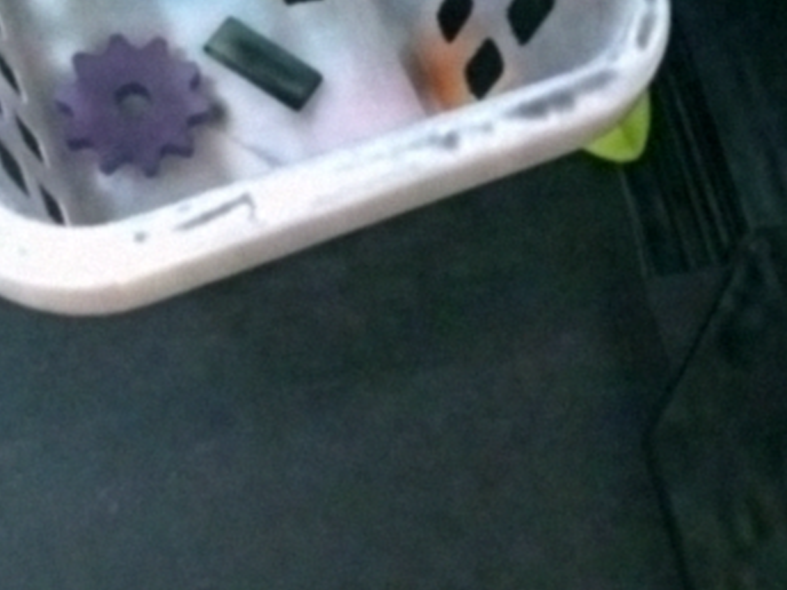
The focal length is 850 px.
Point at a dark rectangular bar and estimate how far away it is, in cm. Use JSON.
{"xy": [248, 60], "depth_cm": 31.8}
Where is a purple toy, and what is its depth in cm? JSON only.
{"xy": [156, 72], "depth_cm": 30.7}
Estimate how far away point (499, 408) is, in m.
0.30
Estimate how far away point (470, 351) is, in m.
0.31
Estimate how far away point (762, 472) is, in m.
0.27
